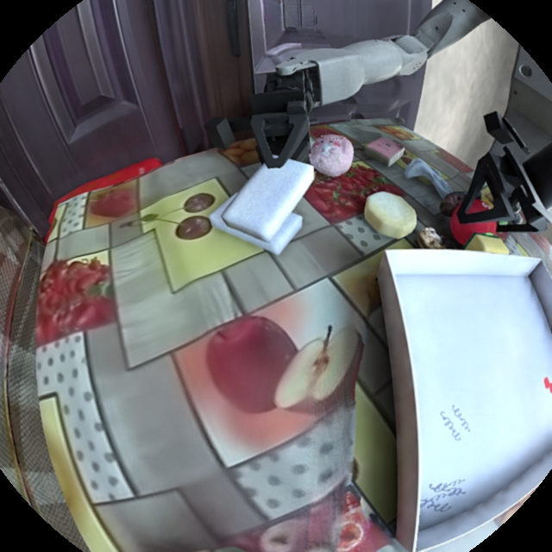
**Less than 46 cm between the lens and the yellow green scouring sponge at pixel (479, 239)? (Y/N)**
Y

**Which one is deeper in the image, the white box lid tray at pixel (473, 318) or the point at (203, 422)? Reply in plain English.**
The white box lid tray at pixel (473, 318) is further away.

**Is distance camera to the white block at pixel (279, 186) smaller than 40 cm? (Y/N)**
Y

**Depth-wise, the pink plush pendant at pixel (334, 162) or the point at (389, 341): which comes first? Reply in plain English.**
It looks like the point at (389, 341) is nearer.

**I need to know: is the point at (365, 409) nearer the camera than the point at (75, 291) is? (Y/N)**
Y

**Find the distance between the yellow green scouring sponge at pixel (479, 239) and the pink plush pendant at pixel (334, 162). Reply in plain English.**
My estimate is 21.2 cm.

